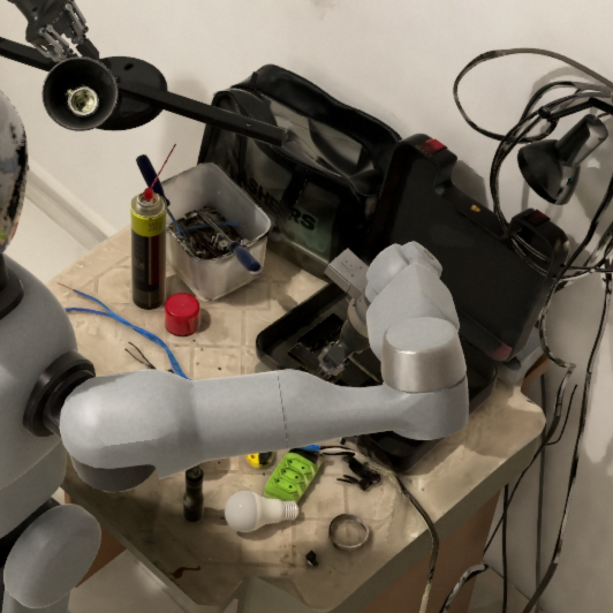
3D distance between the red cap @ (182, 307) and the black cable @ (580, 249) ... 0.62 m
depth reading for the black cable @ (580, 249) ... 2.43 m
distance from camera to the red cap @ (182, 307) ... 2.63 m
point (552, 290) camera distance ... 2.47 m
point (282, 239)–point (105, 517) distance ... 0.57 m
camera depth of point (272, 233) ... 2.73 m
